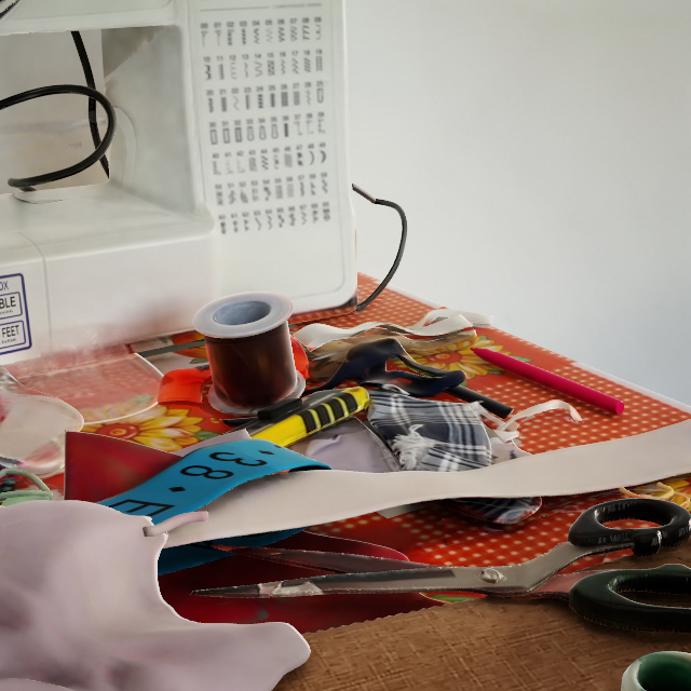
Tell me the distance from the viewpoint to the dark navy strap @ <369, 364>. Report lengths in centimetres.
approx. 77.3 centimeters
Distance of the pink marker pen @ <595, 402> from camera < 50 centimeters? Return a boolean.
false
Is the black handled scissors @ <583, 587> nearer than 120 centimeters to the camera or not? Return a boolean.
true
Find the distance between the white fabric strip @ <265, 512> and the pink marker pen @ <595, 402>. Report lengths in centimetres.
approx. 26.8 centimeters
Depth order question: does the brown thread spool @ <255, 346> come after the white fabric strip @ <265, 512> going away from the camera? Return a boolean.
true
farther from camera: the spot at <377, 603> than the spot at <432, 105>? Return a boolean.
false
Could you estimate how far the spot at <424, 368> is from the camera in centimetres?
approx. 78.4 centimeters
